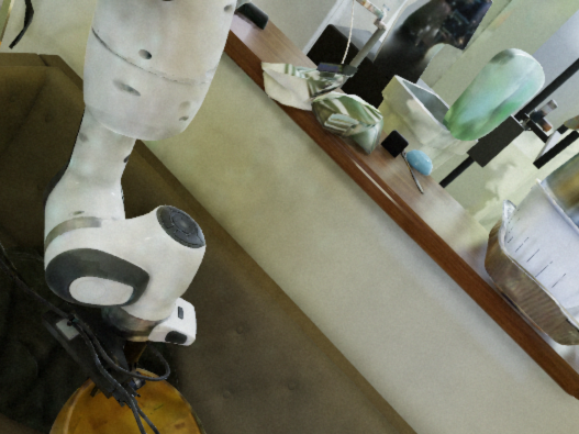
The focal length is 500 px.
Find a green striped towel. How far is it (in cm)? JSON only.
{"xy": [305, 92], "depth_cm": 92.5}
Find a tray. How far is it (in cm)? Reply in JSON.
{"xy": [499, 269], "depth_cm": 87.1}
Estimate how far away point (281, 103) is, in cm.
92.3
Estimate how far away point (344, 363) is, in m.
1.143
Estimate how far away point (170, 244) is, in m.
0.568
